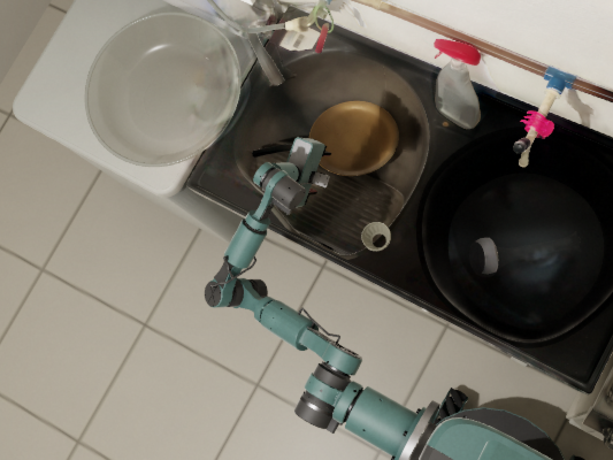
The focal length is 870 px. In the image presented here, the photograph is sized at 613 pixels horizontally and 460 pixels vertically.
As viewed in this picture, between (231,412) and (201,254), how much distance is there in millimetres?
558

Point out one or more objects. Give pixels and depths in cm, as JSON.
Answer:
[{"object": "round brown dish", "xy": [354, 128], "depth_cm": 237.4}, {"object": "wall pipe", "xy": [391, 10], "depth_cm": 191.6}, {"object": "clear spray bottle", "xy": [461, 96], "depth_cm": 197.5}, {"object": "small tapered container", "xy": [375, 225], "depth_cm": 205.8}, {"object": "clear plastic bowl", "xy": [176, 87], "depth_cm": 230.8}]

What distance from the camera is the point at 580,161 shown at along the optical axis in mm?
2072

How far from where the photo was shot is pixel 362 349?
2904mm

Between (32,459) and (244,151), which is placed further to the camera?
(32,459)

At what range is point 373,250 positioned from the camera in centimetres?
202.9

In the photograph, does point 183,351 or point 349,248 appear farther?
point 183,351

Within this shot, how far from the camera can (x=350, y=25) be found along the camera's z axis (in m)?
2.203

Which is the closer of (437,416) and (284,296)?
(437,416)

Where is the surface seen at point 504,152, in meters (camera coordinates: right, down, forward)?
(0.483, -0.189, 2.137)

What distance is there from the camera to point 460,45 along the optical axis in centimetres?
184.2

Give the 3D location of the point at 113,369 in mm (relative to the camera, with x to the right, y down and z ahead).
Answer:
(-677, 490, 3058)

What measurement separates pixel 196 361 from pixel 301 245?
1.061 m

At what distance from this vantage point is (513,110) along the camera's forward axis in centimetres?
208.2

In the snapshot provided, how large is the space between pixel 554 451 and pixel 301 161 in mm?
1206

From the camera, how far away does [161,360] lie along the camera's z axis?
9.945ft

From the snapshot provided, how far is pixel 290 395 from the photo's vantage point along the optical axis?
2.918 meters

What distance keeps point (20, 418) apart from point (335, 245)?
5.199 feet
